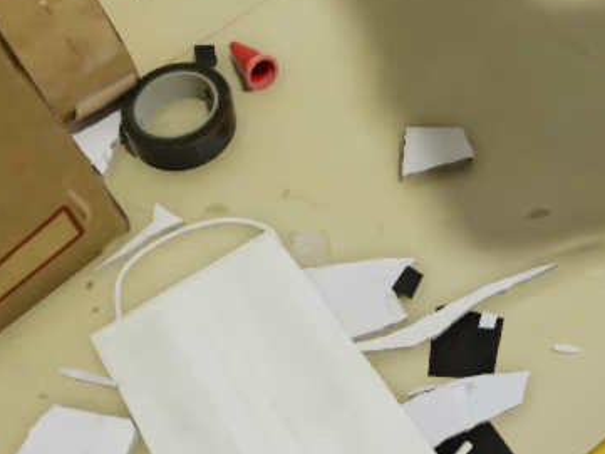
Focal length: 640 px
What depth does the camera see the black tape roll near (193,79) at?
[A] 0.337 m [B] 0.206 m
[A] 0.337 m
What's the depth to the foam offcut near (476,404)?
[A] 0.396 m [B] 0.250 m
[B] 0.250 m
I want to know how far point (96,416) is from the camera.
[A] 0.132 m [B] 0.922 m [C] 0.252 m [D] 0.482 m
[C] 0.252 m
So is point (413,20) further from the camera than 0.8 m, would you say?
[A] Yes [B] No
[B] No
